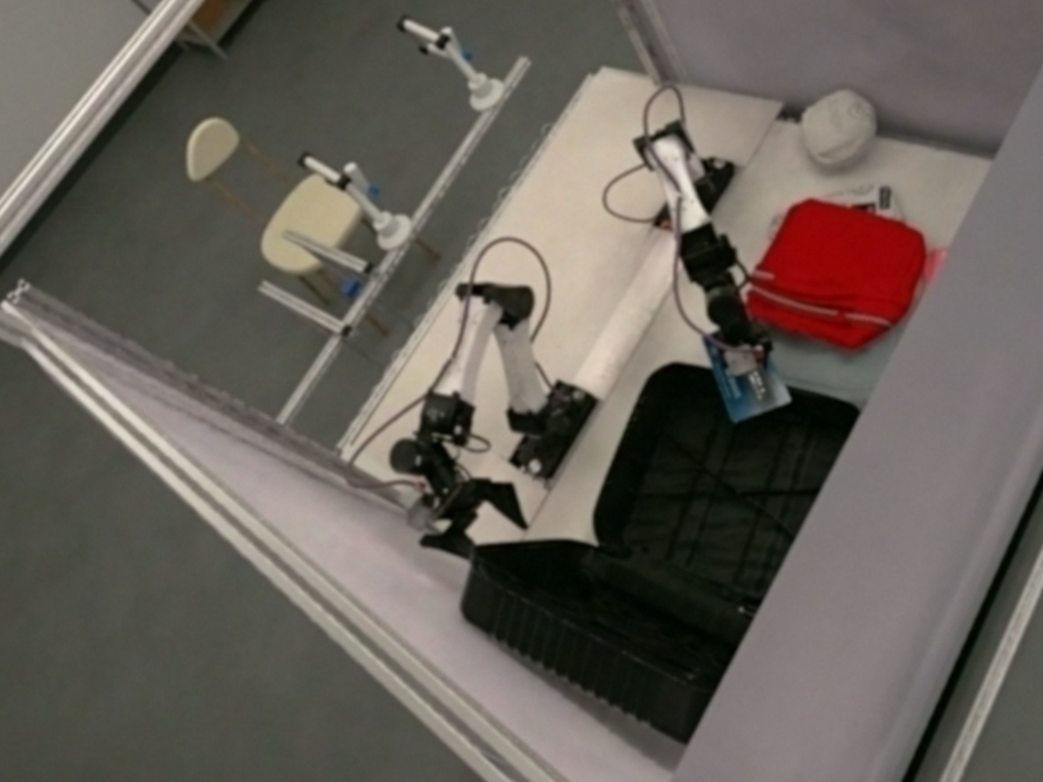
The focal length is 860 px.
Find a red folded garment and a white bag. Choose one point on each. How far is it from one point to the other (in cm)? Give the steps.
Red folded garment: pixel (798, 274), depth ≈ 166.0 cm
White bag: pixel (829, 138), depth ≈ 176.4 cm
Offset across the image ≈ 29.5 cm
Depth offset = 176.4 - 166.0 = 10.4 cm
Straight-line distance = √(offset across the image² + depth offset²) = √(29.5² + 10.4²) = 31.3 cm
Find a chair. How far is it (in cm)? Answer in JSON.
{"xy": [333, 209], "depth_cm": 305.5}
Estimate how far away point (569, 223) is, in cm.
207.7
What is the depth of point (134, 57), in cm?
112.7
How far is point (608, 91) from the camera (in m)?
2.249
